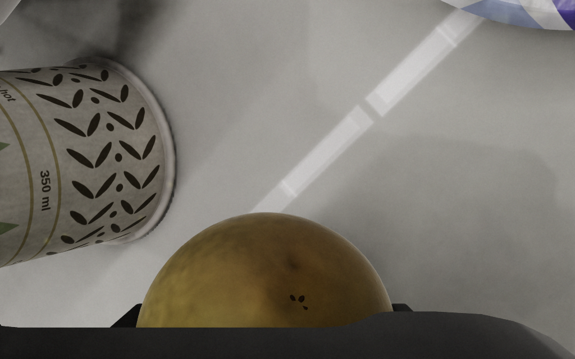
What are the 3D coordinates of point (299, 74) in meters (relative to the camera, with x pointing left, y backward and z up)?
(-0.004, -0.180, 0.040)

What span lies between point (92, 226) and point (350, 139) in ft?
0.347

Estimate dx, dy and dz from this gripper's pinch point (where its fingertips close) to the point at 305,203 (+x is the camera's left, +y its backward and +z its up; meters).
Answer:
(-0.013, -0.056, 0.029)

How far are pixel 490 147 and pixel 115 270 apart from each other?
18.2 cm

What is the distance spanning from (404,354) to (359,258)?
98 millimetres

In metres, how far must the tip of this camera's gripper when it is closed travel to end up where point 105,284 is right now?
0.141

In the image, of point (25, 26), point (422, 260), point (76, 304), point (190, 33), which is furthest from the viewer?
point (76, 304)

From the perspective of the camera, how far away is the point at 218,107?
0.196 meters

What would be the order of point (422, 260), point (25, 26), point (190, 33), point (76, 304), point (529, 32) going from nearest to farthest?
point (529, 32)
point (422, 260)
point (190, 33)
point (25, 26)
point (76, 304)

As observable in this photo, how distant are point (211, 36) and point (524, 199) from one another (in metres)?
0.131

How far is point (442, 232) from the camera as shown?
6.62 inches

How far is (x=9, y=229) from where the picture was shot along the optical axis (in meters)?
0.153

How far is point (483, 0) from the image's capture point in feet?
0.388

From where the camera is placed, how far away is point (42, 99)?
0.550ft

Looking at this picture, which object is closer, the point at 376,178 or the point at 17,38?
the point at 376,178

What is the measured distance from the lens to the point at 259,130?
0.625ft

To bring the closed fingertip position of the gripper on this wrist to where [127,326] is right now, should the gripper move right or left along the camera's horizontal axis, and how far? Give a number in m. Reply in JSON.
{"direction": "left", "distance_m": 0.034}

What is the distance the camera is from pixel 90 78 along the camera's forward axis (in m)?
0.194

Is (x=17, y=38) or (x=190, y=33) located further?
(x=17, y=38)

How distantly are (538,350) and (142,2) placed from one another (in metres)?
0.213

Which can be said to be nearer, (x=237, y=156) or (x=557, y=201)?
(x=557, y=201)

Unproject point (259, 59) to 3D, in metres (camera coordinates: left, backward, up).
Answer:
(0.011, -0.185, 0.047)

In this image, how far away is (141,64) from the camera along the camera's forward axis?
20.8cm

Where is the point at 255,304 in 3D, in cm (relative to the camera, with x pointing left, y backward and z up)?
(0.6, -9.5, -2.5)

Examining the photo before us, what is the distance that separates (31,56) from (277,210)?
14.9 centimetres

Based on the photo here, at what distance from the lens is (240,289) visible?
9.7cm

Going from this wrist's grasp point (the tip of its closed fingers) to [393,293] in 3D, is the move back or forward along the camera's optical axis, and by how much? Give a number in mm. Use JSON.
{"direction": "forward", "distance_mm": 47}
